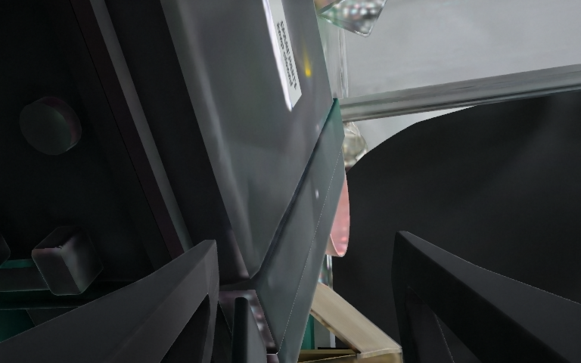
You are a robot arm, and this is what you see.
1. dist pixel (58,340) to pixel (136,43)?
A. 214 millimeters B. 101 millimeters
B.
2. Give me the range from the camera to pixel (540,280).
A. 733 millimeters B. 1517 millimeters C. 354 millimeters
A.
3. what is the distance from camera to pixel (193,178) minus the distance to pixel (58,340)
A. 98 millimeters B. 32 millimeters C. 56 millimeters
A.
